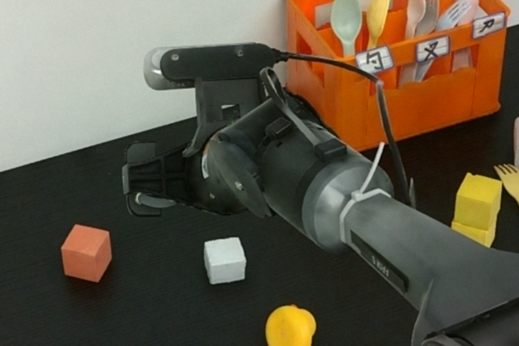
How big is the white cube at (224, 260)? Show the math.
True span ≈ 4.0 cm
Opposite edges: (222, 239), (228, 282)
Span in pixels = √((228 - 222)² + (282 - 239)²) = 43 px
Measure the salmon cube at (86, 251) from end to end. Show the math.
True span ≈ 4.7 cm
Opposite edges: (80, 277), (92, 228)
Span in pixels = √((92 - 80)² + (277 - 228)²) = 50 px
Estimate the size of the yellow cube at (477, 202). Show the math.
True span ≈ 4.8 cm
Opposite edges: (471, 226), (484, 176)
Span in pixels = √((484 - 471)² + (226 - 176)²) = 52 px
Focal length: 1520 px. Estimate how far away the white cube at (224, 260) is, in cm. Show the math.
Depth = focal length × true span / span in pixels = 1520 × 4.0 / 43 = 141.4 cm
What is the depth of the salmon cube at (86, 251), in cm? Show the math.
Depth = focal length × true span / span in pixels = 1520 × 4.7 / 50 = 142.9 cm
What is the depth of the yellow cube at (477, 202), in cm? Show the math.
Depth = focal length × true span / span in pixels = 1520 × 4.8 / 52 = 140.3 cm
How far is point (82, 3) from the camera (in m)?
1.478
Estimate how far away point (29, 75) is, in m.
1.502
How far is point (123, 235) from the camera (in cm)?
147.2
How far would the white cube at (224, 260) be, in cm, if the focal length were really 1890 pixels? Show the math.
Depth = focal length × true span / span in pixels = 1890 × 4.0 / 43 = 175.8 cm
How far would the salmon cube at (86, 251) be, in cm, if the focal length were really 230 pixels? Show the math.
Depth = focal length × true span / span in pixels = 230 × 4.7 / 50 = 21.6 cm
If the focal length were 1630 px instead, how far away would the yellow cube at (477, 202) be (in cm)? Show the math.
Depth = focal length × true span / span in pixels = 1630 × 4.8 / 52 = 150.5 cm
